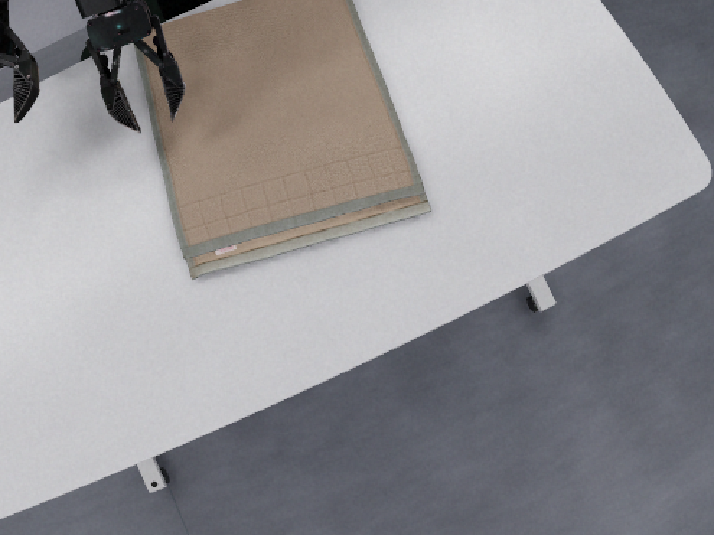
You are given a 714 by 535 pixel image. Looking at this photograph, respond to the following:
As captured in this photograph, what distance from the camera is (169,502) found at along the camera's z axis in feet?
5.133

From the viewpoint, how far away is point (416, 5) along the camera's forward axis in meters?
1.005

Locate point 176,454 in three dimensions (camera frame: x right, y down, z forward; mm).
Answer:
(-430, 455, 1594)

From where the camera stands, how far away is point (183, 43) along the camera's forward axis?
97.9 cm

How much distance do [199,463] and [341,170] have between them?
96.5 cm

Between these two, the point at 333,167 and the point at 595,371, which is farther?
the point at 595,371

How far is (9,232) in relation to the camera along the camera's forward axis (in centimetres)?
91.1

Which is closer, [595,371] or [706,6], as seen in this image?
[595,371]

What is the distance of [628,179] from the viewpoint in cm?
93.1

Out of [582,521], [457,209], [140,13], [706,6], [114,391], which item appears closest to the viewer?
[140,13]

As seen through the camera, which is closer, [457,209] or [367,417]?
[457,209]

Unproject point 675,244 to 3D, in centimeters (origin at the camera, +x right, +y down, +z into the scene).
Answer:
(86.4, -6.1, 174.6)

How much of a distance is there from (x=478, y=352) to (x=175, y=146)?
3.256ft

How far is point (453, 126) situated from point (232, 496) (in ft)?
3.473

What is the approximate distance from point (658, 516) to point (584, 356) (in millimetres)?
458

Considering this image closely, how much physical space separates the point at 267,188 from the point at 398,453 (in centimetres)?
90.7

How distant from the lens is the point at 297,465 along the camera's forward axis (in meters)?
1.595

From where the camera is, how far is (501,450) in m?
1.610

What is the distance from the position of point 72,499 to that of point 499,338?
113.3cm

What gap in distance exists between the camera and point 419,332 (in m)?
0.876

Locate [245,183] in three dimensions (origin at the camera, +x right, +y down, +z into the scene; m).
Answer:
(-0.148, -0.113, 0.918)

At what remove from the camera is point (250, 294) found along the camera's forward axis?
0.889 m

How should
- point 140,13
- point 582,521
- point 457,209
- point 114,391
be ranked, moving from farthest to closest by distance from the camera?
point 582,521 > point 457,209 > point 114,391 > point 140,13
